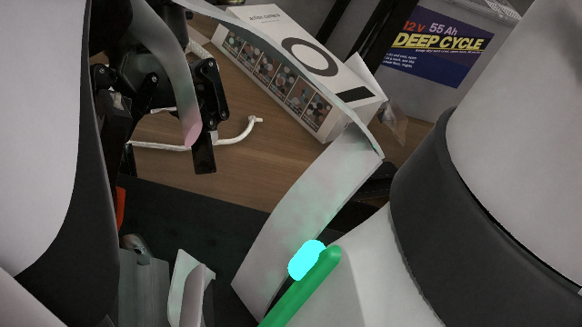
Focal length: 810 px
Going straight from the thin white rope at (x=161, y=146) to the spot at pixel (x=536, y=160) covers 67.4 cm.
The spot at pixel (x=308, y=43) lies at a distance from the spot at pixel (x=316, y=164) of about 80.9 cm.
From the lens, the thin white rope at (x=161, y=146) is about 89.0 cm away.
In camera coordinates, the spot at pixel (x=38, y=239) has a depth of 20.9 cm.
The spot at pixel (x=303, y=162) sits 101.3 cm from the camera.
